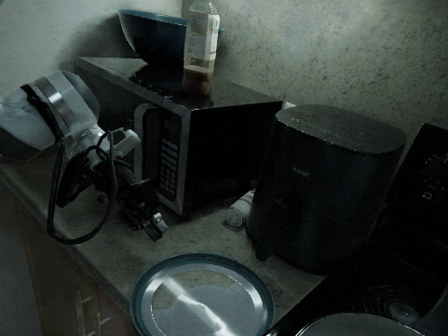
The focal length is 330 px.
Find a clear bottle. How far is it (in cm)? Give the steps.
Location: (199, 28)
Opposite edges: (184, 44), (215, 46)
Size in pixels = √((215 - 184)² + (46 - 44)²) = 31 px
Real size ≈ 6.7 cm
Distance = focal length · real size / size in pixels = 330 · 6.7 / 31 = 71.3 cm
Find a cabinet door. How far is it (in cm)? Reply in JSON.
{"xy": [64, 285], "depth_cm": 91.0}
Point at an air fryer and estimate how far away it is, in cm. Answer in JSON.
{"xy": [315, 251], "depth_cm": 69.2}
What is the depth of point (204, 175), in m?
0.784
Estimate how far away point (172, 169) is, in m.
0.751
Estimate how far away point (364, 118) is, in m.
0.774
